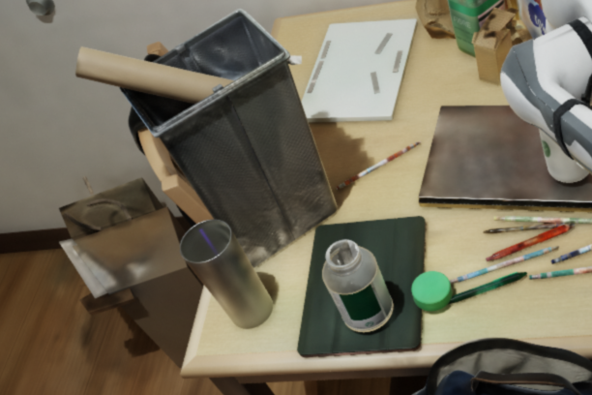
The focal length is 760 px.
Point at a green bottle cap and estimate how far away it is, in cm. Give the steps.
Location: (429, 294)
Endpoints: (427, 272), (436, 310)
Apparent size = √((436 − 427)² + (310 − 272)²) = 39 px
True size ≈ 6.4 cm
Depth = focal length × true size ÷ apparent size = 760 × 6.4 ÷ 39 = 124.7 cm
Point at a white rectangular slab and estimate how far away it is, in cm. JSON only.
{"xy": [372, 51], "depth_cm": 158.9}
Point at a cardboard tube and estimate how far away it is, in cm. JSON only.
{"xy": [165, 83], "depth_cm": 107.7}
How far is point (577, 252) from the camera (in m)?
1.181
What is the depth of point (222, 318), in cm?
125.1
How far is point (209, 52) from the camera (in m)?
1.154
